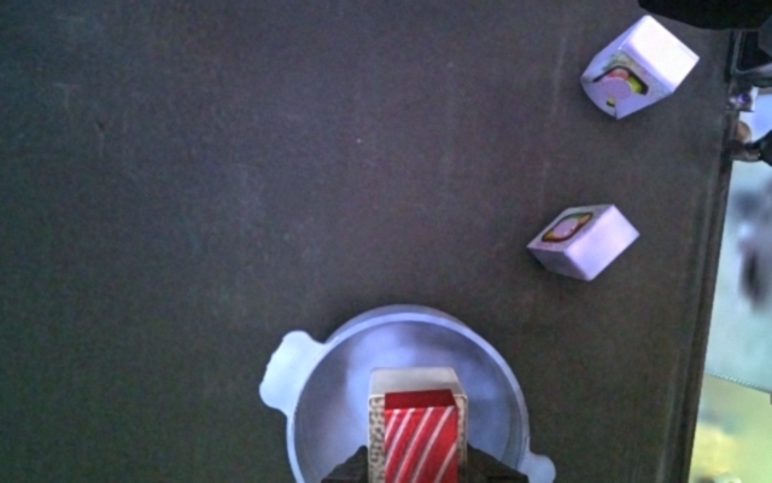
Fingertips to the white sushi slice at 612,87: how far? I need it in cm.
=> From the fingertips, the distance to the white sushi slice at 612,87 comes to 22.3 centimetres.
